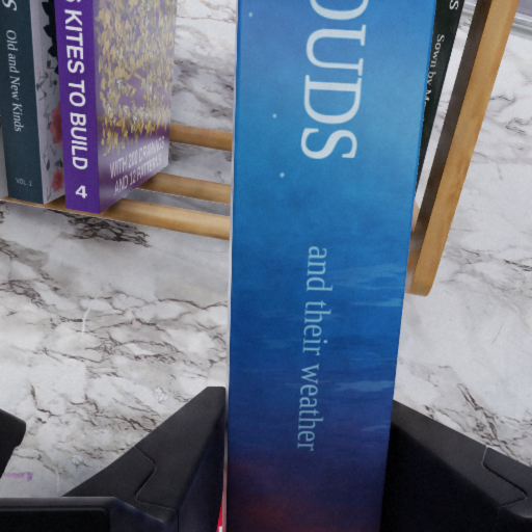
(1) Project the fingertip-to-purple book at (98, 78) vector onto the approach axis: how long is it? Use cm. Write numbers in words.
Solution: Eighteen centimetres.
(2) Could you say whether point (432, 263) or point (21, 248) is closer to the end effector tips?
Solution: Point (432, 263).
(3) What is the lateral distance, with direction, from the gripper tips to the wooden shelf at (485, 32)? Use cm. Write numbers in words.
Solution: Right ten centimetres.
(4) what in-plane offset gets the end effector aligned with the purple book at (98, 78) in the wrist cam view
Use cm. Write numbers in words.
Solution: Left eight centimetres, then up nine centimetres.
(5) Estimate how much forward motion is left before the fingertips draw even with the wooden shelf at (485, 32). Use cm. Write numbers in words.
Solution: Thirteen centimetres.
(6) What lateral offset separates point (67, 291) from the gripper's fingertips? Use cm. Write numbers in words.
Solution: Left fourteen centimetres.
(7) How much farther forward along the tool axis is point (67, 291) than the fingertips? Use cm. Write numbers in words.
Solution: Twenty-eight centimetres.
